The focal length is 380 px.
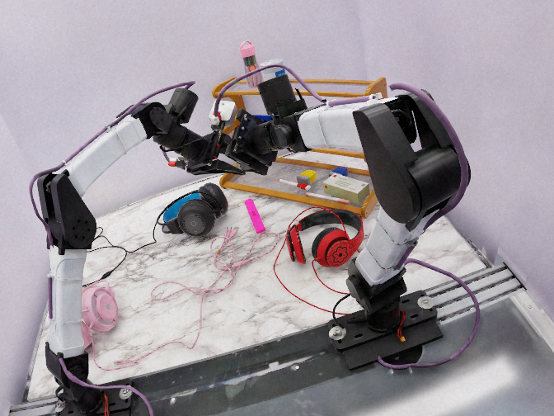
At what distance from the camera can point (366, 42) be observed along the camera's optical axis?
1111 millimetres

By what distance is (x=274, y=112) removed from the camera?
629 mm

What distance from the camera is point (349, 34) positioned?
3.675 feet

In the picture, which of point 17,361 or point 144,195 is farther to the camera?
point 144,195

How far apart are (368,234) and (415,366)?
1.234 ft

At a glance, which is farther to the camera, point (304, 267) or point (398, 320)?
point (304, 267)

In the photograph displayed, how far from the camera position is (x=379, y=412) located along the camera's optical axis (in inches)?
20.51

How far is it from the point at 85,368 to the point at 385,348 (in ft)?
1.81

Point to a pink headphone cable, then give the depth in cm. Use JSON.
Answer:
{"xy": [240, 263], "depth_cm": 87.7}

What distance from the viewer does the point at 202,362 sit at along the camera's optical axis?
687 millimetres

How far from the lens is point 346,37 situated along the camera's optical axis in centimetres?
112.5

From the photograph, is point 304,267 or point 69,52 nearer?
point 304,267

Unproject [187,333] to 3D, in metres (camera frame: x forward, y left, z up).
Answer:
(0.756, 0.195, -0.261)

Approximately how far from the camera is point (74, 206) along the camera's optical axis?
0.55 m

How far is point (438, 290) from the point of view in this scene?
0.69 m

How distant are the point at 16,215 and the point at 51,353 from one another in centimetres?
62.8

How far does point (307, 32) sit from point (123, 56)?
0.57 metres

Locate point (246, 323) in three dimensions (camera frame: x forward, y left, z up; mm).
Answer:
(741, 64, -234)
